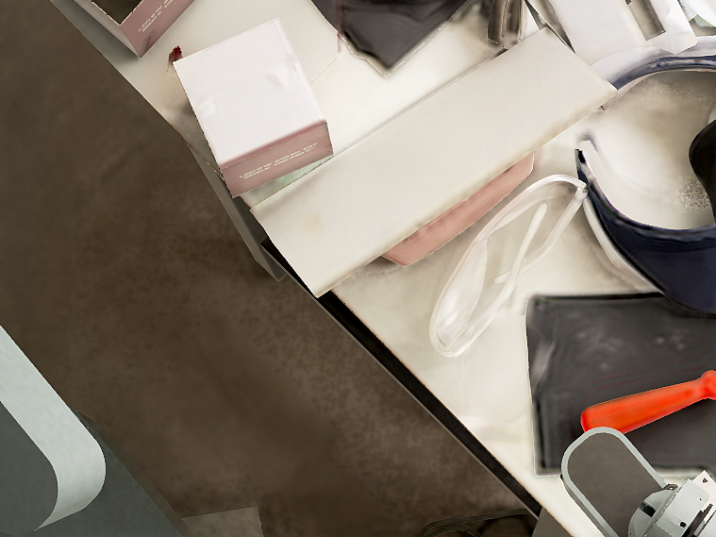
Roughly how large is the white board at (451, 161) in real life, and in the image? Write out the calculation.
Physical span ≈ 26.6 cm
Opposite edges: (288, 262), (597, 72)
Span in pixels = √((597 − 288)² + (262 − 72)²) = 363 px
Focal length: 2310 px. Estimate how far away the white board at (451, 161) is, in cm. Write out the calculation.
Depth = focal length × physical span ÷ span in pixels = 2310 × 26.6 ÷ 363 = 169.3 cm
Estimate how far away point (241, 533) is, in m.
2.48
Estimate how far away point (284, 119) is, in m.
1.67
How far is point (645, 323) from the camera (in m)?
1.73
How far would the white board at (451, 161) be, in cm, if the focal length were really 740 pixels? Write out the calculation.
Depth = focal length × physical span ÷ span in pixels = 740 × 26.6 ÷ 363 = 54.2 cm
